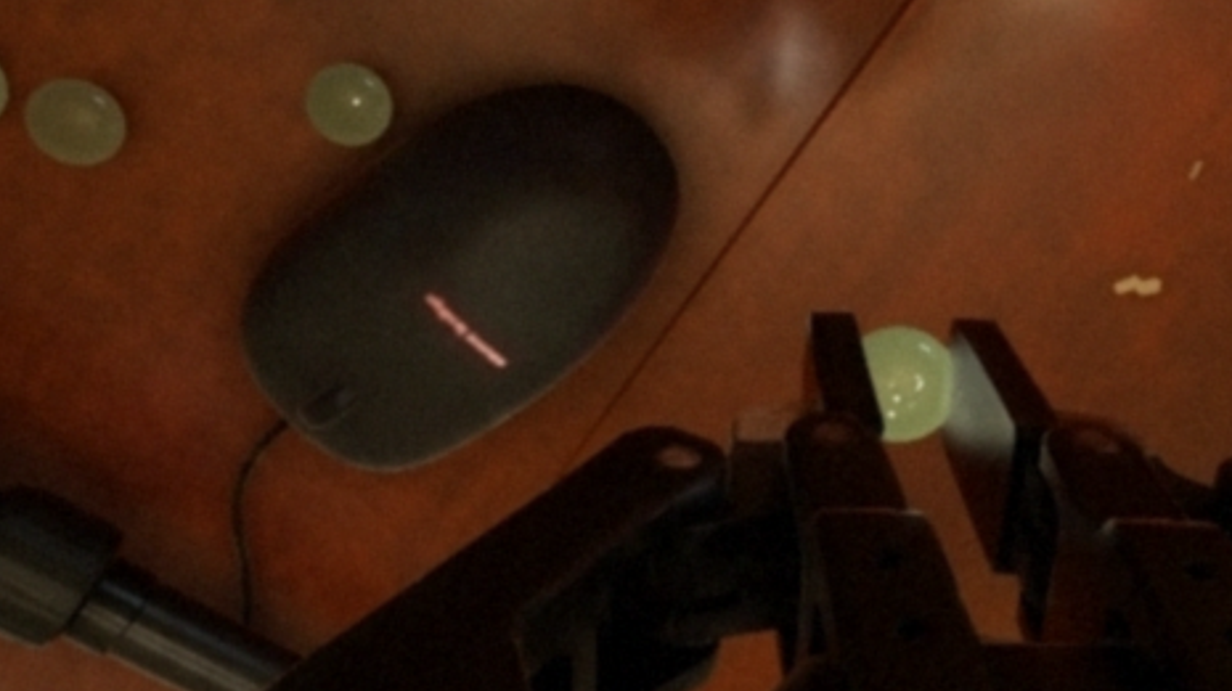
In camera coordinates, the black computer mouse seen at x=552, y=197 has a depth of 0.218 m.
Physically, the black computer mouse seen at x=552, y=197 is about 0.103 m in length.
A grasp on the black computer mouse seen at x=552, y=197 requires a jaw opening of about 0.061 m.
